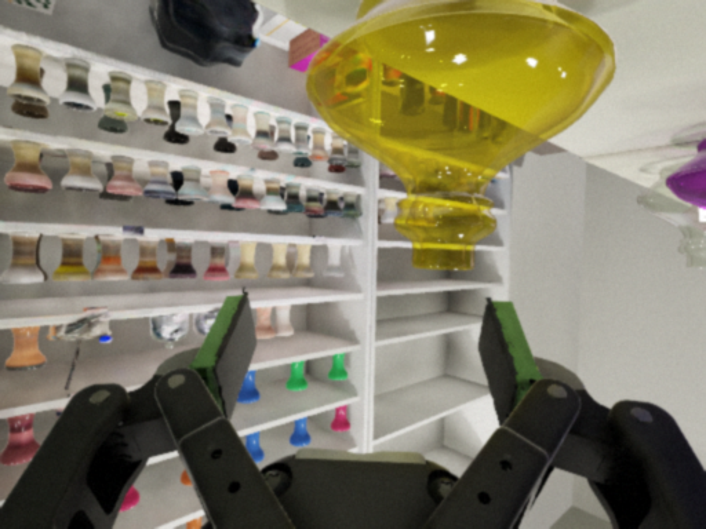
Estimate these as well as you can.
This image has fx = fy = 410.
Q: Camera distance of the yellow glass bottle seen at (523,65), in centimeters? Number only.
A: 15.0
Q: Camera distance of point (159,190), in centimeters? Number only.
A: 81.1
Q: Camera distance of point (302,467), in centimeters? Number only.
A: 9.2
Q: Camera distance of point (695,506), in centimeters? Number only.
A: 8.1
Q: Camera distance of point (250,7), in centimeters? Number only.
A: 94.5
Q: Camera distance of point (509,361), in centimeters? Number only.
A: 11.9
